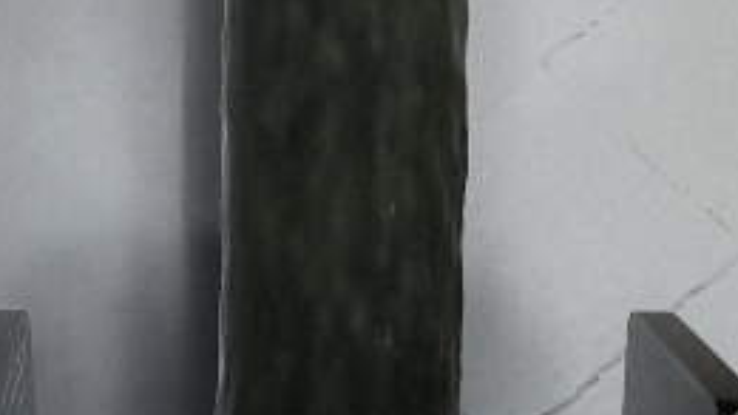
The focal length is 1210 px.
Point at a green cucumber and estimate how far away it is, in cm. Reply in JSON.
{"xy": [302, 285], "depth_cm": 16.4}
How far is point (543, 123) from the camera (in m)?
0.223
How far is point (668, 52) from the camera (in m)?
0.234
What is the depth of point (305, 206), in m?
0.167
